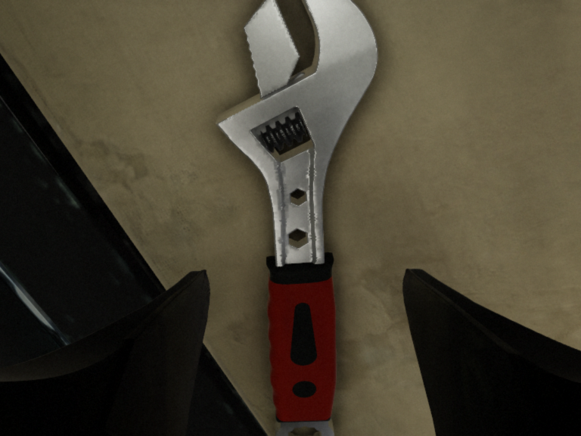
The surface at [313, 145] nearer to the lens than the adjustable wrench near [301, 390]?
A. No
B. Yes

B

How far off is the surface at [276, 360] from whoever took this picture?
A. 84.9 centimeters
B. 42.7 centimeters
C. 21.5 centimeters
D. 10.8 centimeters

C

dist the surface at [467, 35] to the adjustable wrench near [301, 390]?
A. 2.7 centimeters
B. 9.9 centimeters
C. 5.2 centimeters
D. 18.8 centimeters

D

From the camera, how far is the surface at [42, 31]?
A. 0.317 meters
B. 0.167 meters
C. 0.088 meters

B

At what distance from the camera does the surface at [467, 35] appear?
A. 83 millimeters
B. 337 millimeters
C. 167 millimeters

C

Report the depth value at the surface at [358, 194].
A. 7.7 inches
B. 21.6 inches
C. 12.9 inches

A

